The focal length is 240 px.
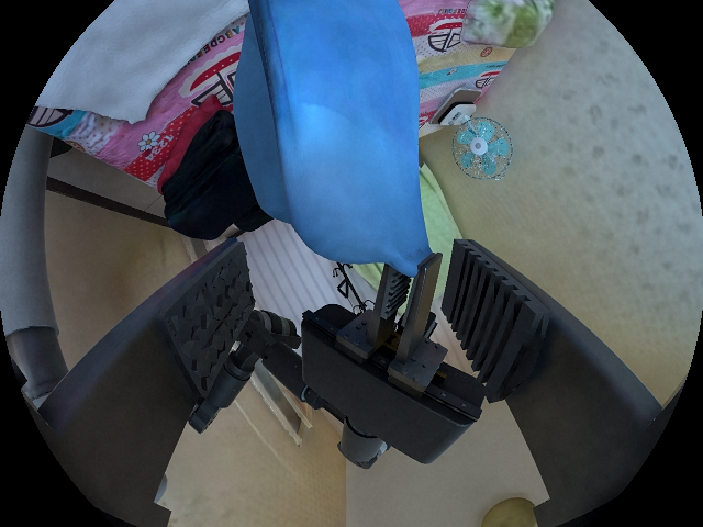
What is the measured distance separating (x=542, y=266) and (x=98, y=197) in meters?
2.71

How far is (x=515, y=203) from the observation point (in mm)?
1279

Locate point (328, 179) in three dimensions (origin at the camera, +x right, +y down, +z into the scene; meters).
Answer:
(-0.009, -0.034, 0.094)

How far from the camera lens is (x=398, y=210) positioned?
0.377 feet

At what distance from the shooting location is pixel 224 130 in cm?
43.5

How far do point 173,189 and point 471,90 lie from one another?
126.0cm

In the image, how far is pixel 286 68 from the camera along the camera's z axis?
0.240ft

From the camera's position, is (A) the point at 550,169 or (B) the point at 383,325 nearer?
(B) the point at 383,325

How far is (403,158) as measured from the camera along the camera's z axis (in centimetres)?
11.6

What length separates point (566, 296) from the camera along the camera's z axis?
1134mm

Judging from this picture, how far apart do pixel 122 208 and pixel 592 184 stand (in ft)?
8.10

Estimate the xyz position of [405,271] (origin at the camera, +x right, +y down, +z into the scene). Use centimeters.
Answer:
(2.5, 0.4, 11.1)

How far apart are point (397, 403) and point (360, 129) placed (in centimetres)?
15.5

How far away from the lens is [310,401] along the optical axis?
323 mm

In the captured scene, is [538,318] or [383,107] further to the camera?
[383,107]

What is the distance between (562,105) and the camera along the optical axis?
0.61 metres

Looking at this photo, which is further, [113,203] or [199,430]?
[113,203]

